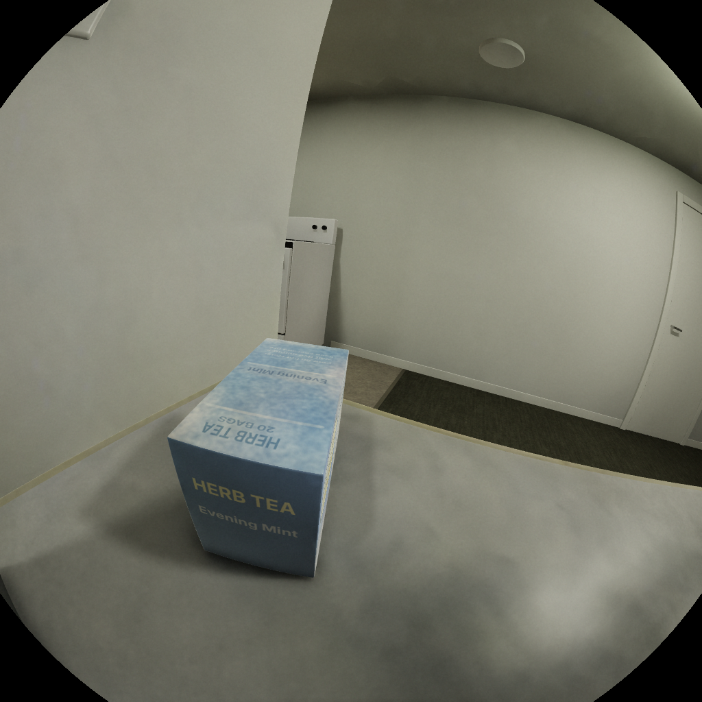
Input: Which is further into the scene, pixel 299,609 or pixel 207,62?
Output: pixel 207,62
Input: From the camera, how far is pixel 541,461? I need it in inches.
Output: 9.2 in
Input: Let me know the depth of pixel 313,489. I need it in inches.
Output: 3.8 in
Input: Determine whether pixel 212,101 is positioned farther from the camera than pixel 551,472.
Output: yep
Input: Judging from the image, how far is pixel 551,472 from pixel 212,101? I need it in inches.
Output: 24.9 in
